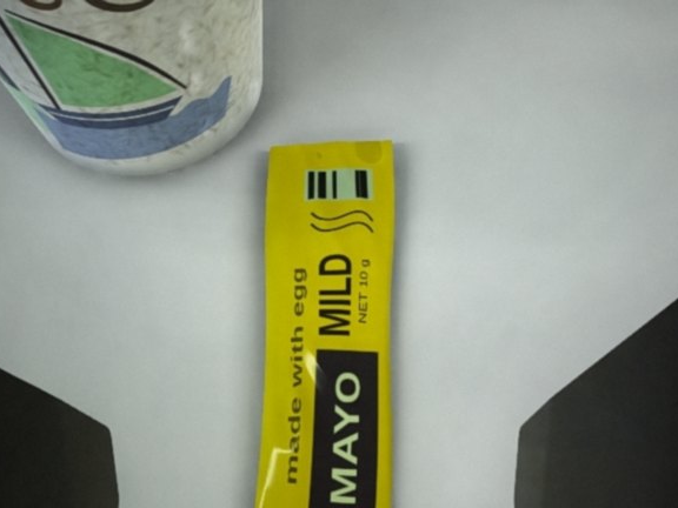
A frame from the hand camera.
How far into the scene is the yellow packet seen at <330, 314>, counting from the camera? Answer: 0.175 meters
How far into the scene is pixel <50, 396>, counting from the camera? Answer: 0.083 meters
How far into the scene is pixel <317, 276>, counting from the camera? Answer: 0.179 meters
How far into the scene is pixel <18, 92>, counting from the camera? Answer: 0.183 meters
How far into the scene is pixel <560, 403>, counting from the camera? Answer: 0.080 meters
